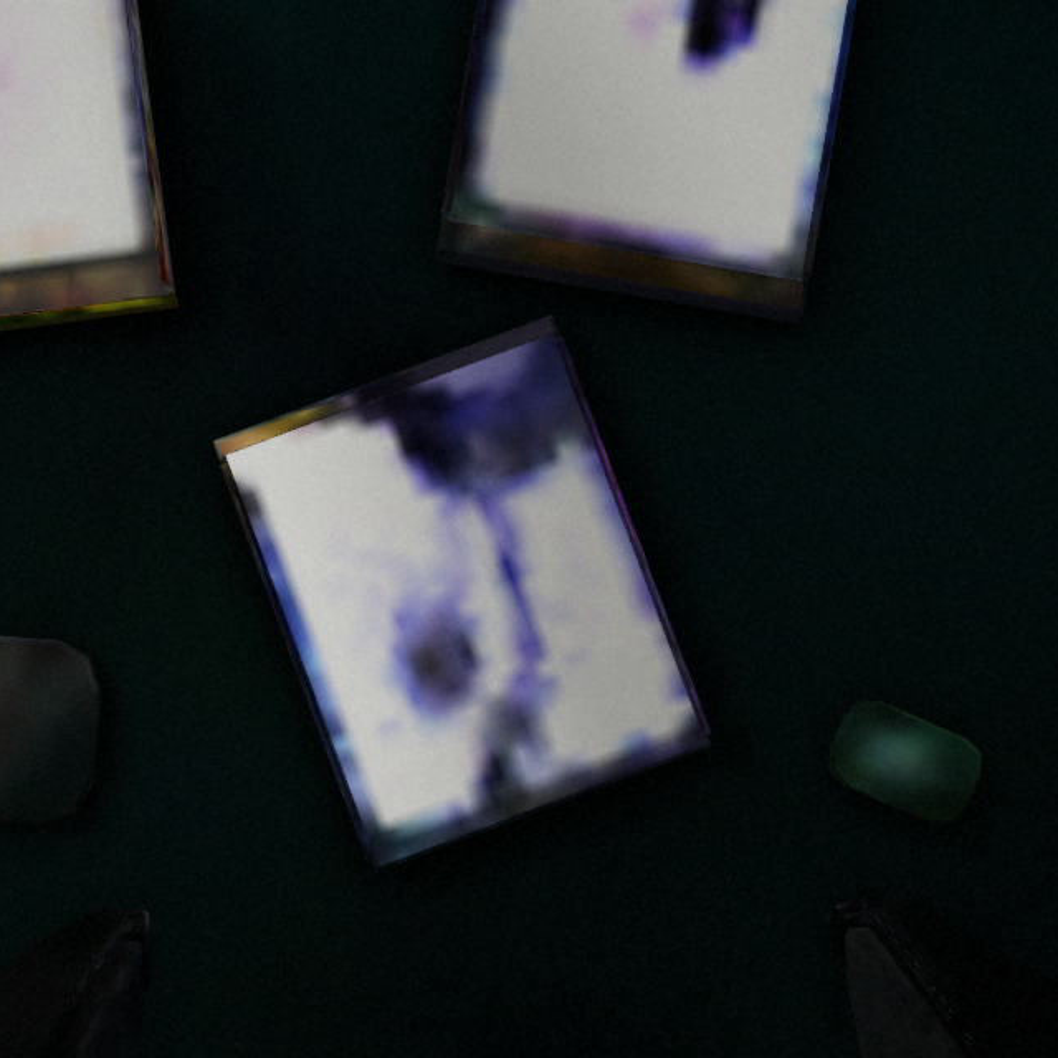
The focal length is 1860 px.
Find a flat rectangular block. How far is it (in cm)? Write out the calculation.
Pixel: (448, 488)
Edges: (382, 378), (544, 809)
Span in pixels = √((544 - 382)² + (809 - 378)²) = 460 px
Physical span ≈ 3.4 cm
Depth = focal length × physical span / span in pixels = 1860 × 3.4 / 460 = 13.7 cm
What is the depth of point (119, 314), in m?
0.14
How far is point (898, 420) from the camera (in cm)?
14.1
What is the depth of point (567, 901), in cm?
14.0
